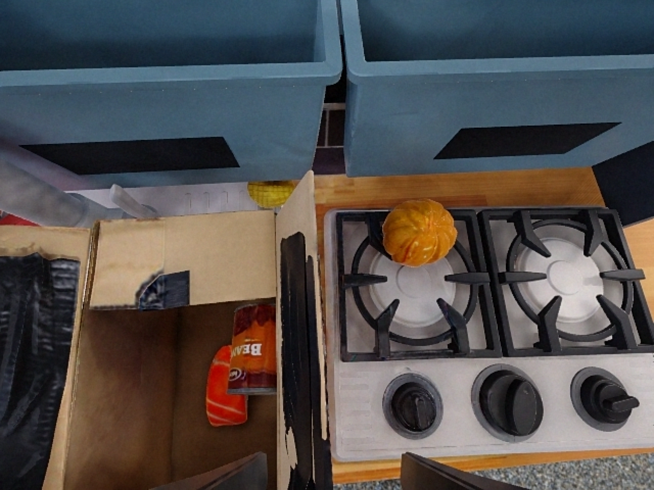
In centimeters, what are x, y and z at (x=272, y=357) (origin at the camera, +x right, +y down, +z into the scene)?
(-4.0, 8.3, 21.2)

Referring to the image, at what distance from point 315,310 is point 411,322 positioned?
6.53 inches

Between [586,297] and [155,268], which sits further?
[586,297]

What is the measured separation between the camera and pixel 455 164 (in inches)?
9.71

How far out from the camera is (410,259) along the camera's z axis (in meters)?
0.233

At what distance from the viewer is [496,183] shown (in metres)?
0.321

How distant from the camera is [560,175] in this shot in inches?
12.84

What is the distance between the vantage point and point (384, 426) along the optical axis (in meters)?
0.239

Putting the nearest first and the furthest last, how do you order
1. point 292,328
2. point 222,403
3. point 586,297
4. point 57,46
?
1. point 292,328
2. point 57,46
3. point 222,403
4. point 586,297

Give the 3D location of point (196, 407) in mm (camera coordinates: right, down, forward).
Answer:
(-112, 141, 250)

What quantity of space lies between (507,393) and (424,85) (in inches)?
9.54

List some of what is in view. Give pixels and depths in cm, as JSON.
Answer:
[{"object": "stove knob", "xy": [610, 394], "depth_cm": 23.7}, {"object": "orange toy pumpkin", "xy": [427, 218], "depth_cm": 22.9}]

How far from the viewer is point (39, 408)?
0.145 meters

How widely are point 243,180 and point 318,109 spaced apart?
11.6cm

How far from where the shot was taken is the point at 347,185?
0.314m

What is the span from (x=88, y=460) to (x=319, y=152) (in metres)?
0.268

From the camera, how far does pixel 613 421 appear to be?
0.774 ft

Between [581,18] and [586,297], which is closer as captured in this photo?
[581,18]
